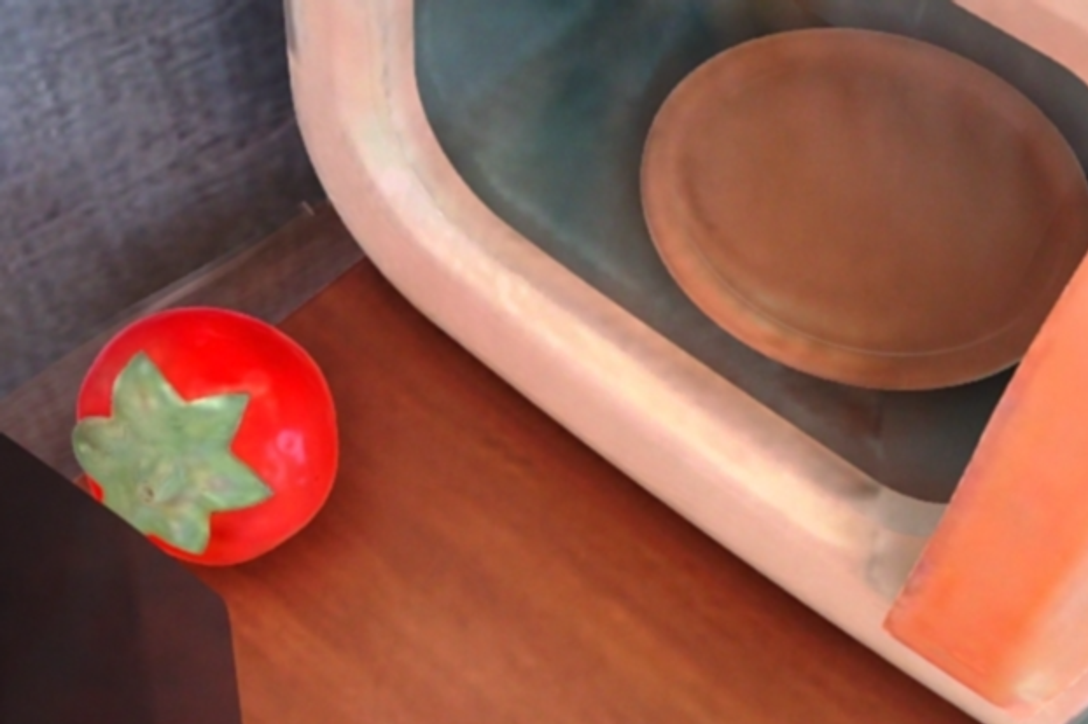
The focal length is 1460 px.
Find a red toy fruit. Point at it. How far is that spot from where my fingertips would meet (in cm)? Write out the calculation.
Where the fingertips would meet: pixel (721, 670), depth ≈ 9.4 cm
Red toy fruit: pixel (207, 431), depth ≈ 21.8 cm
Forward = object depth - fingertip depth = 21.8 - 9.4 = 12.4 cm
Right of the fingertips ≈ -7.3 cm
Down from the fingertips ≈ -1.1 cm
Distance = sqrt(forward^2 + right^2 + down^2) = sqrt(12.4^2 + (-7.3)^2 + (-1.1)^2) = 14.4 cm
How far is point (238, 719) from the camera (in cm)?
9.5
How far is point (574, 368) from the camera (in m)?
0.250
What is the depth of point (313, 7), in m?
0.234
